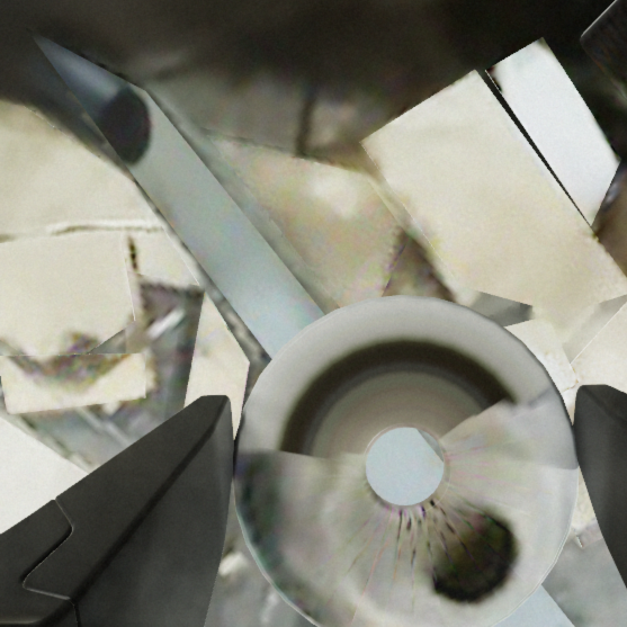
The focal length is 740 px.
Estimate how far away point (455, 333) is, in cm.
11.0
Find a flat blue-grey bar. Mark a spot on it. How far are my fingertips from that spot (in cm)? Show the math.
Where the fingertips would meet: pixel (393, 423), depth ≈ 11.1 cm
Flat blue-grey bar: pixel (244, 248), depth ≈ 20.2 cm
Forward = object depth − fingertip depth = 20.2 − 11.1 = 9.1 cm
Right of the fingertips ≈ -3.6 cm
Down from the fingertips ≈ -2.9 cm
Distance = √(forward² + right² + down²) = √(9.1² + (-3.6)² + (-2.9)²) = 10.2 cm
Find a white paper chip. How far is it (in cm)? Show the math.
Location: (534, 75)
Opposite edges: (514, 54), (606, 192)
Size in pixels = √((606 − 514)² + (192 − 54)²) = 166 px
Real size ≈ 4.5 cm
Depth = focal length × real size / size in pixels = 740 × 4.5 / 166 = 20.1 cm
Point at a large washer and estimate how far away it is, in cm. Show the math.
Location: (467, 372)
Opposite edges: (233, 460), (577, 460)
Size in pixels = 577 − 233 = 344 px
Real size ≈ 5.0 cm
Depth = focal length × real size / size in pixels = 740 × 5.0 / 344 = 10.8 cm
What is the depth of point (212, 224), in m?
0.202
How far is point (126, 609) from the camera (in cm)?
6.7
